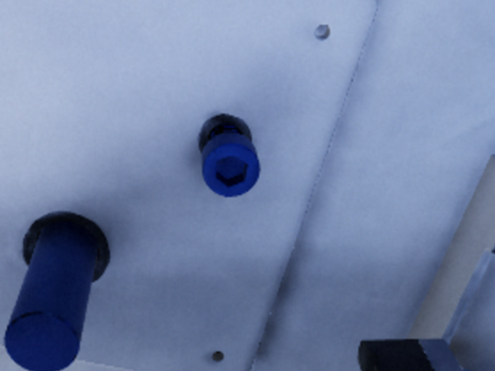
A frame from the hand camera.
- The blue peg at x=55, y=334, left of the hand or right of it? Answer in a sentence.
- To bring the tool in line with the blue peg at x=55, y=334, nudge it left.
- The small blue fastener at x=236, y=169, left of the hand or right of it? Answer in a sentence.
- To bring the tool in line with the small blue fastener at x=236, y=169, nudge it right.
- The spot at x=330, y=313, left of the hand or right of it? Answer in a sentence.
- To bring the tool in line with the spot at x=330, y=313, nudge it right.
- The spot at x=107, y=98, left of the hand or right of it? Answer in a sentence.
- To bring the tool in line with the spot at x=107, y=98, nudge it left.
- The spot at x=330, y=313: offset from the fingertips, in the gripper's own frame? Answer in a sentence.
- The fingertips will meet the spot at x=330, y=313 after a gripper-frame move of 4.5 centimeters right, 2.8 centimeters down and 6.4 centimeters forward.
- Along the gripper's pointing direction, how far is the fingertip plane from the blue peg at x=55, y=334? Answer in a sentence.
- The axial distance from the jaws to the blue peg at x=55, y=334 is 1.3 centimeters.
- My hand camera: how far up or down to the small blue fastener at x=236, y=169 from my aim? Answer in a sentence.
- The gripper's vertical error to the small blue fastener at x=236, y=169, expressed in its own frame, is 2.4 centimeters up.
